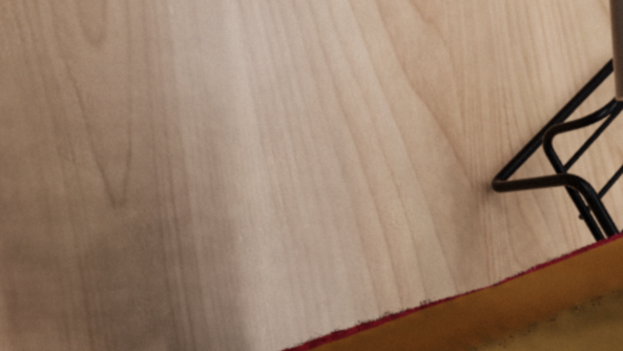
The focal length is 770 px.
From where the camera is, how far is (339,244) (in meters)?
0.257

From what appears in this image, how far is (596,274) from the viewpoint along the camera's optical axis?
128 mm

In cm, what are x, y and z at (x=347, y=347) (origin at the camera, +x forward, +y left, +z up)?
(11.2, -0.5, -2.5)

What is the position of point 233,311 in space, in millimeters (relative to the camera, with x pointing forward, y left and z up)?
(236, 24, -42)

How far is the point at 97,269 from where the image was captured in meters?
0.216

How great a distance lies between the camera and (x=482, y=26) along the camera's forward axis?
299 millimetres

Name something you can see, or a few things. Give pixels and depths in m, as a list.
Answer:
- black wire rack (608, 225): 0.256 m

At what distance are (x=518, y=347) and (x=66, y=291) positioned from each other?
0.144 metres

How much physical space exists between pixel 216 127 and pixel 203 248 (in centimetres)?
3.8

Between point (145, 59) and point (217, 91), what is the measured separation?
0.081 feet

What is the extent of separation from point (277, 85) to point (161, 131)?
43 mm

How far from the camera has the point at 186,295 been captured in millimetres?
229

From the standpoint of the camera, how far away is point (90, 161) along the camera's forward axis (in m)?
0.218

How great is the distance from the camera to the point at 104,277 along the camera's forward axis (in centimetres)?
21.7

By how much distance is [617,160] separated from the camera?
0.331m
